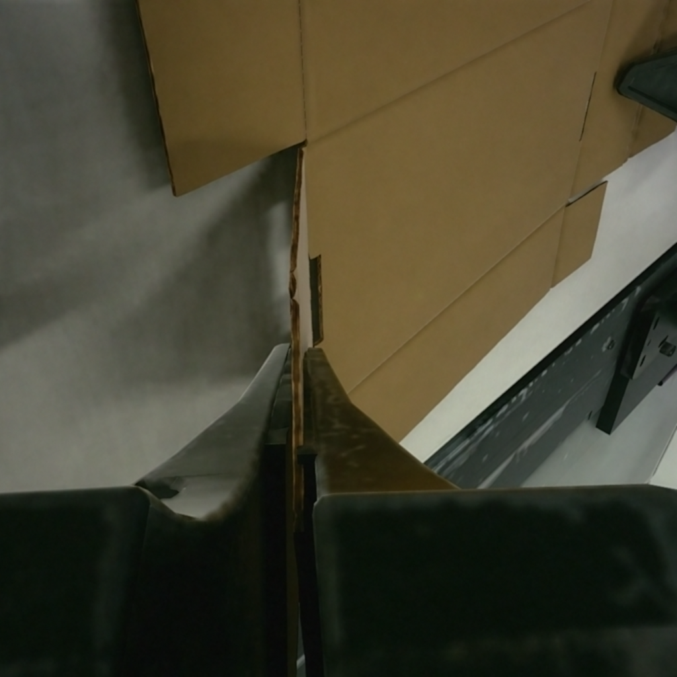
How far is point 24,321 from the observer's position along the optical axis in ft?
0.487

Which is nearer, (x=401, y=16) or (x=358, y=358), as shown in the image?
(x=401, y=16)

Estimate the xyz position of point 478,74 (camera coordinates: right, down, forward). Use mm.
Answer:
(43, -80, 208)

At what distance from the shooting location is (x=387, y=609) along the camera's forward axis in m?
0.033

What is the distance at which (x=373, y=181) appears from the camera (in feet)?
0.614

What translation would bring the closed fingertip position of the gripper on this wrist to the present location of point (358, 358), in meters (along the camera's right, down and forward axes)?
(0.015, 0.006, 0.076)

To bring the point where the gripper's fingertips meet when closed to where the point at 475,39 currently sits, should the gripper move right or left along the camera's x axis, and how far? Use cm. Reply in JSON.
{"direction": "right", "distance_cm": 4.8}

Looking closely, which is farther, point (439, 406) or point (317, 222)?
point (439, 406)

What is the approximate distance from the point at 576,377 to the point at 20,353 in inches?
15.27

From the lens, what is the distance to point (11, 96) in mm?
126

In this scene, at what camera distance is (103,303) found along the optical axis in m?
0.161

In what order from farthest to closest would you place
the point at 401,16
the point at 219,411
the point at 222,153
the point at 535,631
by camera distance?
the point at 219,411
the point at 401,16
the point at 222,153
the point at 535,631

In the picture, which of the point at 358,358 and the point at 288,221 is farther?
the point at 358,358

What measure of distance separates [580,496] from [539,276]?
30.7 centimetres

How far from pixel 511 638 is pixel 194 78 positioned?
119 millimetres

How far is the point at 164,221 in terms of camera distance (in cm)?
16.3

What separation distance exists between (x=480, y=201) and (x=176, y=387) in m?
0.127

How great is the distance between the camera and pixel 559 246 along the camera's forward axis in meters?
0.336

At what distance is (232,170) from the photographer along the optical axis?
0.473 ft

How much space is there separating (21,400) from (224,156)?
7.3cm

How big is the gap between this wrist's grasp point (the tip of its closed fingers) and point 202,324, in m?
0.051

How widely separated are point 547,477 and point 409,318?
345mm

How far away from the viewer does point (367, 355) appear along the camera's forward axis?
0.226 metres

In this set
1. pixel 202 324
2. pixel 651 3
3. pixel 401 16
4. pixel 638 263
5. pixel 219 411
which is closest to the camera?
pixel 401 16

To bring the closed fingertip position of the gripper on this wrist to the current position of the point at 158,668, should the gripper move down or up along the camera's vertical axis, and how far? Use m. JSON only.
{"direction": "down", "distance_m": 0.018}

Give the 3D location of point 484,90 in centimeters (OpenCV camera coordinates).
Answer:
(4.6, -7.7, 21.5)

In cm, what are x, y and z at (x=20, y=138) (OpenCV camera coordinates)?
(-6.0, -3.8, 13.0)
